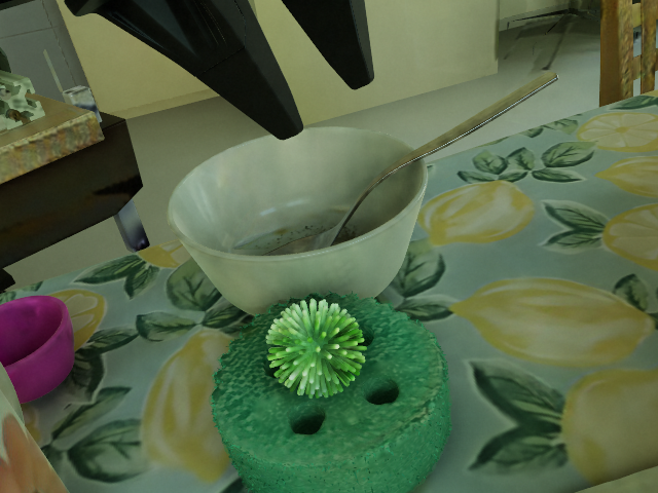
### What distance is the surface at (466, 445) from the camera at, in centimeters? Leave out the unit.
23

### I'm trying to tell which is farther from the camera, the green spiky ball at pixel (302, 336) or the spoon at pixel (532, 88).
spoon

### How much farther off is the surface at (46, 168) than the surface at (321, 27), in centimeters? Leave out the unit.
31

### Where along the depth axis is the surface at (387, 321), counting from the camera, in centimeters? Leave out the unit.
25

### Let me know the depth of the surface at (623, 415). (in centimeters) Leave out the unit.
24

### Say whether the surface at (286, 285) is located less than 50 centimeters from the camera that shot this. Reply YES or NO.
YES

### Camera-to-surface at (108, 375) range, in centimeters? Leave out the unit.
30

